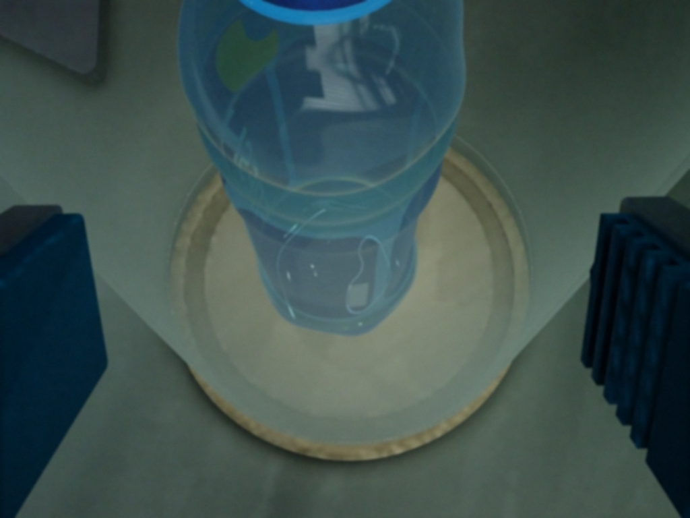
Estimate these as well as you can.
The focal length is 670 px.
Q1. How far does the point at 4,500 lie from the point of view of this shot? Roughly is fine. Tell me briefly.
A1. It's roughly 0.06 m from the lens.

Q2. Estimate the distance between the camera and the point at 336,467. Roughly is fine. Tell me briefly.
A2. About 0.29 m from the camera.

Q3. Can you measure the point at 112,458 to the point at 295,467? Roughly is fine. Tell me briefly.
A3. The distance is about 0.08 m.

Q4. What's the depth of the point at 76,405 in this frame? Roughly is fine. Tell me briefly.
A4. The point at 76,405 sits about 0.08 m away.

